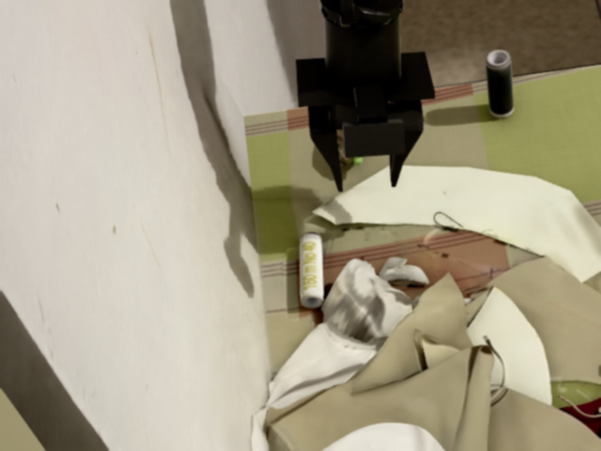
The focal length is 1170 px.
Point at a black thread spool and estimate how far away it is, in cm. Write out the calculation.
Position in the image: (501, 85)
Endpoints: (487, 85), (512, 83)
Apparent span = sqrt((512 - 487)^2 + (85 - 83)^2) = 25 px
Physical span ≈ 2.2 cm
Depth = focal length * physical span / apparent span = 1170 * 2.2 / 25 = 103.0 cm
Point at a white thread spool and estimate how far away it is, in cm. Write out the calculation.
Position in the image: (311, 300)
Endpoints: (299, 270), (322, 269)
Apparent span = sqrt((322 - 299)^2 + (270 - 269)^2) = 23 px
Physical span ≈ 1.9 cm
Depth = focal length * physical span / apparent span = 1170 * 1.9 / 23 = 96.7 cm
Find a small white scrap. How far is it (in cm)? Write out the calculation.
Position in the image: (407, 274)
Endpoints: (381, 269), (425, 275)
Apparent span = sqrt((425 - 381)^2 + (275 - 269)^2) = 44 px
Physical span ≈ 3.7 cm
Depth = focal length * physical span / apparent span = 1170 * 3.7 / 44 = 98.4 cm
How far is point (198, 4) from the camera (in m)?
1.059
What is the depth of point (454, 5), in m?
2.272
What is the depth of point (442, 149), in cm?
103.7
